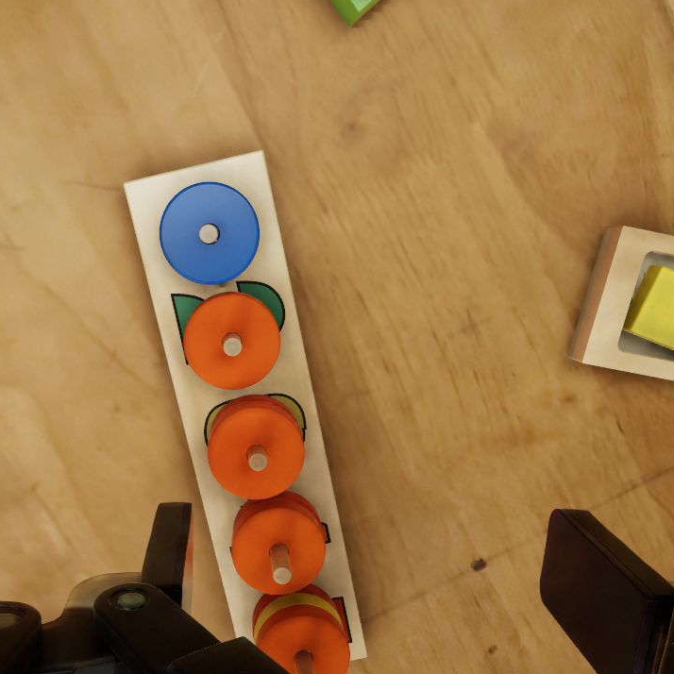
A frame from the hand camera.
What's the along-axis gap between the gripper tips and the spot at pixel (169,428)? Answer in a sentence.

Moving straight along its axis, the tool tip reaches the level of the spot at pixel (169,428) after 14.6 centimeters.

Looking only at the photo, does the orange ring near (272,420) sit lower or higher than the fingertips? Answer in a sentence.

In the photo, the orange ring near (272,420) appears higher than the fingertips.

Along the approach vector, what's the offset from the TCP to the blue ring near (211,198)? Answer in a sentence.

The blue ring near (211,198) lies ahead of the gripper tips, along the gripper axis, by 12.9 centimeters.

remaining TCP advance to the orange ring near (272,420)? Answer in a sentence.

Looking down the gripper's axis, the fingertips are behind the orange ring near (272,420) by 11.4 centimeters.

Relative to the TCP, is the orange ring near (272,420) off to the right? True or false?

False.

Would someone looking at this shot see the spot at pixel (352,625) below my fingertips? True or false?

True.

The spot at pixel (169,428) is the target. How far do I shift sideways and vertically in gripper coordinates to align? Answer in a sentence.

It's 5.2 centimeters to the left and 2.5 centimeters down in the gripper's frame.

